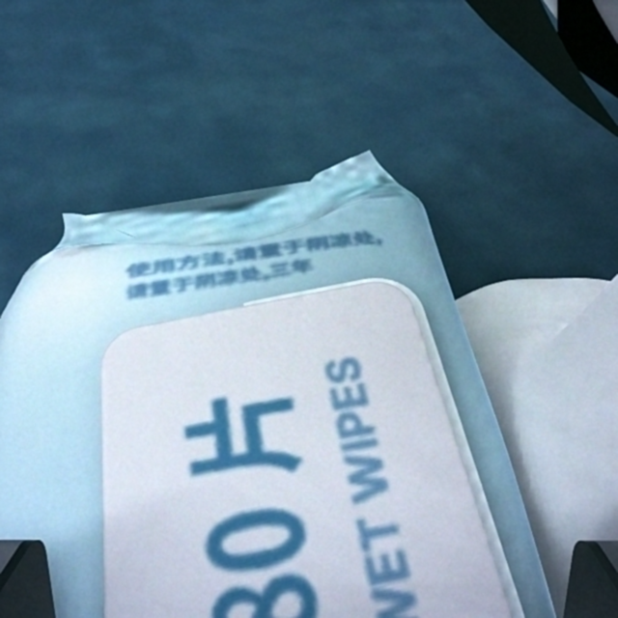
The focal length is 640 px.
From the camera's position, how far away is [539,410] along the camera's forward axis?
13.5 centimetres

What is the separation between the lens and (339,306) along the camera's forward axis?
142 mm

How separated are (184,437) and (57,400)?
3.1 centimetres

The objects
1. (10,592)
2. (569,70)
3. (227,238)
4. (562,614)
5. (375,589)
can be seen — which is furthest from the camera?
(227,238)

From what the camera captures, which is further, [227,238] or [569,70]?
[227,238]

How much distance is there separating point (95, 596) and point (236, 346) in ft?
0.178

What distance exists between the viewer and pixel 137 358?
0.457 feet

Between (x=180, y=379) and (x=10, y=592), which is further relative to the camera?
(x=180, y=379)

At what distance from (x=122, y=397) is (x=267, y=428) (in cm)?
3.2

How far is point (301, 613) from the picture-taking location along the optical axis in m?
0.110

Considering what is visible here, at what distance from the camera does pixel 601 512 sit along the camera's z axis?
118 mm

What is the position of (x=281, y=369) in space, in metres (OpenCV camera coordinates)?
(-0.006, 0.013, 0.135)

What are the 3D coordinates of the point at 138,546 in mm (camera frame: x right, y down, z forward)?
(-31, 44, 119)

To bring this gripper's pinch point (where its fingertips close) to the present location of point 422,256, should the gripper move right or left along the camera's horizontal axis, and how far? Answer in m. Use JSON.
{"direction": "right", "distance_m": 0.028}

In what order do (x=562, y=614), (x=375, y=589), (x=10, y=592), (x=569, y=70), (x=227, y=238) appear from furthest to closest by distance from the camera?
(x=227, y=238)
(x=562, y=614)
(x=375, y=589)
(x=10, y=592)
(x=569, y=70)

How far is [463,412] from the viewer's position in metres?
0.134

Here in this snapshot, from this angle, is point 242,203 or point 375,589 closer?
point 375,589

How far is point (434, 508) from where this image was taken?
0.386 feet

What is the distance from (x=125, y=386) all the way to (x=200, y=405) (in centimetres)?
1.7

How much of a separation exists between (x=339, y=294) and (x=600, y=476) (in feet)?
0.206

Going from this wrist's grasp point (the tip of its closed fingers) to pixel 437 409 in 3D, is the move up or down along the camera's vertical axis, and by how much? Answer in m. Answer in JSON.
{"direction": "up", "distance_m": 0.022}

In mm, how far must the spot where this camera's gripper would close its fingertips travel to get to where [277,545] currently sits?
12

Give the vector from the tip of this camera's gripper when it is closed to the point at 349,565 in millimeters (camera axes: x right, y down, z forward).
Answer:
(7, 3, 8)

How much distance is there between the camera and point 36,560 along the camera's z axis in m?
0.096

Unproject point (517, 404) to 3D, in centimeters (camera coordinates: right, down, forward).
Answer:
(4.7, 2.2, 14.7)

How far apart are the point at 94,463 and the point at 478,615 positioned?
7.7cm

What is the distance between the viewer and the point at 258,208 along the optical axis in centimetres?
18.6
